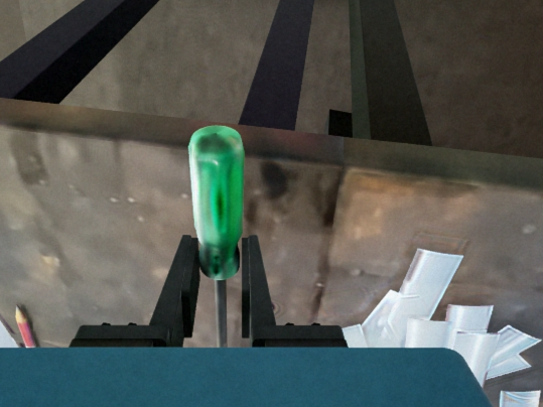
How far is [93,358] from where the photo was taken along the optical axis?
0.117 meters

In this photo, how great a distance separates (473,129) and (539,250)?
1.076 meters

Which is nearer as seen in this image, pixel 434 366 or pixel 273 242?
pixel 434 366

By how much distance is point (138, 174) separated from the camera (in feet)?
0.786

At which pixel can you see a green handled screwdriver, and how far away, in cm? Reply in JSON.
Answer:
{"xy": [220, 163], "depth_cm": 16.0}

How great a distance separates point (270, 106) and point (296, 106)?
3.1 cm

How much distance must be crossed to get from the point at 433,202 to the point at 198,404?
16.3cm

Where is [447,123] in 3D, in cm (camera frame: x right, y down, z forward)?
(44.5, -20.2, 122.4)

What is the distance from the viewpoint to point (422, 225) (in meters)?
0.240

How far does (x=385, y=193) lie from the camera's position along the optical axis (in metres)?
0.230

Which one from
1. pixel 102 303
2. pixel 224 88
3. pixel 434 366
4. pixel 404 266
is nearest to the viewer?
pixel 434 366

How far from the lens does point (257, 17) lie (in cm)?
110.6

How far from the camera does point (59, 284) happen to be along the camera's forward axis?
0.307 metres

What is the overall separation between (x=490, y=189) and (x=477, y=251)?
39mm

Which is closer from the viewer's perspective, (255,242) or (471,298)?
(255,242)

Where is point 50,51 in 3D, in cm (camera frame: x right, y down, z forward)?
(-29.6, -20.3, 61.4)

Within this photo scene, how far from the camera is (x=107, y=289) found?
0.304m

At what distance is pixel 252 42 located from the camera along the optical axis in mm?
1144
